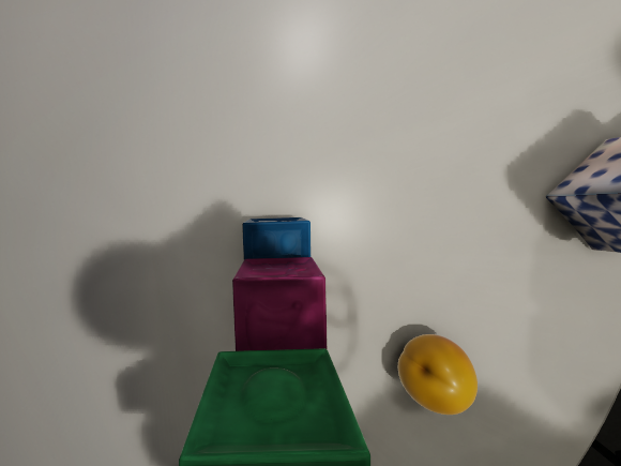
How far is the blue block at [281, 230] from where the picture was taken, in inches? 7.7 inches.
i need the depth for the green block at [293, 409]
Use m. 0.092 meters.
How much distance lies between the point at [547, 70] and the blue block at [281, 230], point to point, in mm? 295 millimeters.
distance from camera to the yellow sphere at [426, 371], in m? 0.238 meters.
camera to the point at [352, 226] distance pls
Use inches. 10.1 inches.
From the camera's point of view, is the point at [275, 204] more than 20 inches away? Nope.
